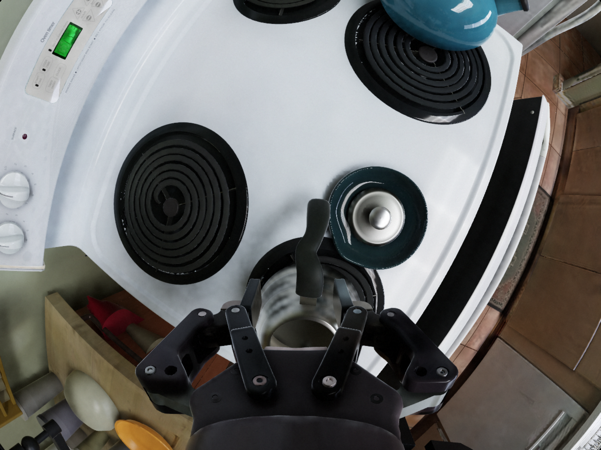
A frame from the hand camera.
In which direction and by how much should the end effector translate sideways to align with the stove knob at pixel column 11, row 185 (cm)? Leave out the unit. Count right as positive. -36.1
In which direction and by how much should the end effector translate sideways to align with the kettle lid (cm)? Leave out the unit. Use signs: + is right. +9.1
In which direction and by how much should the end effector translate sideways to align with point column 369, row 28 (cm)? Leave out the unit. Positive means right. +10.5
